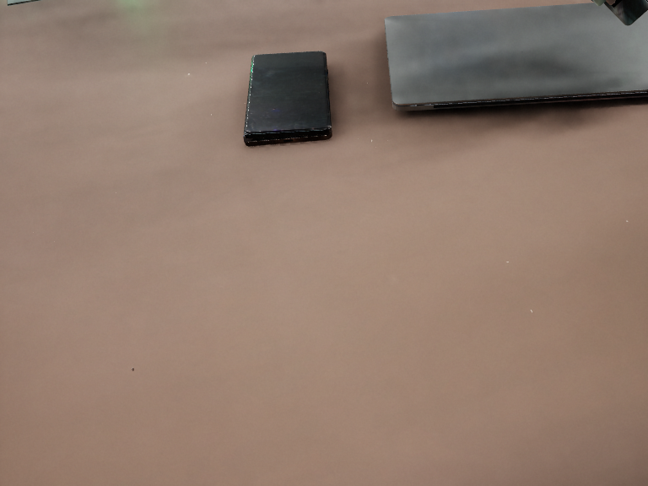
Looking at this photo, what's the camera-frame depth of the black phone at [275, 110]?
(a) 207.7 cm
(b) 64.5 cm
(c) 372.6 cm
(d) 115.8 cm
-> b
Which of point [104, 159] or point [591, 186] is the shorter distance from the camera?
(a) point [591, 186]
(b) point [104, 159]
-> a
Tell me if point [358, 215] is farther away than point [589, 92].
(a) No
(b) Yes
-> a
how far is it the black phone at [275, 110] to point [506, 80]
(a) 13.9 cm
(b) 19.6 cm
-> b
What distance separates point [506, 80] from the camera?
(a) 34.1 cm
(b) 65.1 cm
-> b
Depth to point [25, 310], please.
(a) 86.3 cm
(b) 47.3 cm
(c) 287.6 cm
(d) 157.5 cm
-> b
